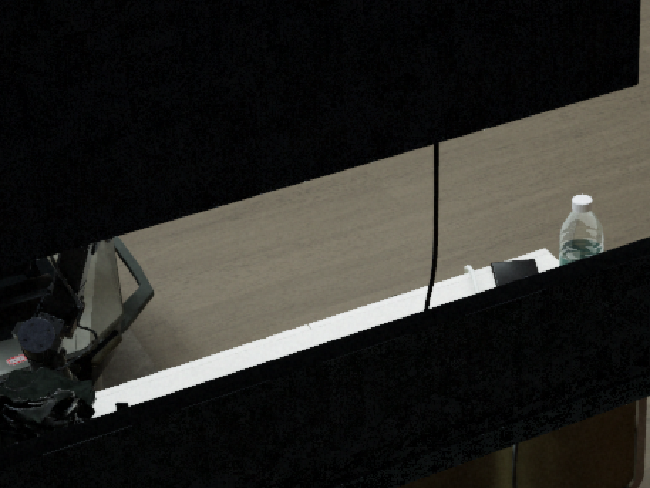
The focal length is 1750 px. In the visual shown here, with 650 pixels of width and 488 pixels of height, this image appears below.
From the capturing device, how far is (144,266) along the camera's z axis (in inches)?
150.02

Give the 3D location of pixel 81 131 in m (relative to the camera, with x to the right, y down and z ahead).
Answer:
(-0.290, -0.134, 2.084)

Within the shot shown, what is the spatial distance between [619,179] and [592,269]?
1522mm

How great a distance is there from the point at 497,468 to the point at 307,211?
1.354 m

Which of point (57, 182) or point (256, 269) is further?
point (256, 269)

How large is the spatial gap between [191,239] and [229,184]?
1.741 metres

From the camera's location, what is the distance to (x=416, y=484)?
265.5 centimetres

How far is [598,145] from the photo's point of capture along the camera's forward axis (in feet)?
13.562

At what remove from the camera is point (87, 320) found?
10.361 feet

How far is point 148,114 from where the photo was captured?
211.3cm

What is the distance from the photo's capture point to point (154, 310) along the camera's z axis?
366.0cm

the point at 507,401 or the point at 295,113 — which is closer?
the point at 295,113

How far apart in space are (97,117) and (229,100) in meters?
0.171

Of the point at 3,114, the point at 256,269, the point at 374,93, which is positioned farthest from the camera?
the point at 256,269

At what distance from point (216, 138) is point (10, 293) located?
3.810 ft

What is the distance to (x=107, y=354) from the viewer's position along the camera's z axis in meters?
3.138

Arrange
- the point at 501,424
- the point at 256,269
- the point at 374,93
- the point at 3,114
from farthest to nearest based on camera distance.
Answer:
the point at 256,269, the point at 501,424, the point at 374,93, the point at 3,114

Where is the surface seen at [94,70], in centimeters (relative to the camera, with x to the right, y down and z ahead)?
(-27.1, -20.4, 205.4)

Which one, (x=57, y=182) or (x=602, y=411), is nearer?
(x=57, y=182)

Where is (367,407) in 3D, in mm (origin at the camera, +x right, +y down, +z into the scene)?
(59, 228, 2434)

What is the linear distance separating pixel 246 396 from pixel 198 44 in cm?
54.4

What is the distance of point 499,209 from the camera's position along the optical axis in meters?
3.915

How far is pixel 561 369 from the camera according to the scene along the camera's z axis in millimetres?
2564
